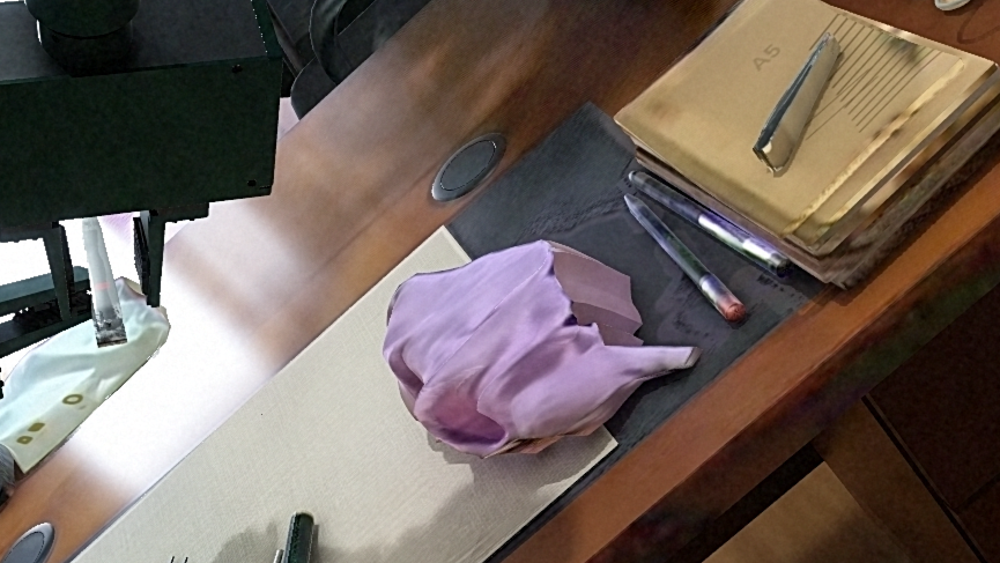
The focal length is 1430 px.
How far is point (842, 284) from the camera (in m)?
0.640
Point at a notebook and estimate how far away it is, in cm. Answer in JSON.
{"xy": [698, 104], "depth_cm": 74.8}
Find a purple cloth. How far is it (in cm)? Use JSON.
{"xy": [543, 313], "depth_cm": 69.9}
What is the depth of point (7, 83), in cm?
54.7
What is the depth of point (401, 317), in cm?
75.6
